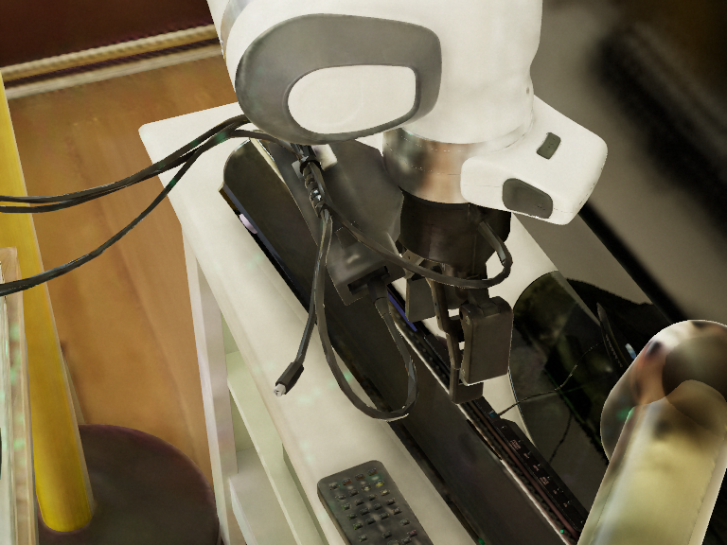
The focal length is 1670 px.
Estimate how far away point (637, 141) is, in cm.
119.9
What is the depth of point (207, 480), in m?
2.103
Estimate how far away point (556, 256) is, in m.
1.385
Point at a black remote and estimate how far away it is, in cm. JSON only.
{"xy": [355, 492], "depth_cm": 124.4}
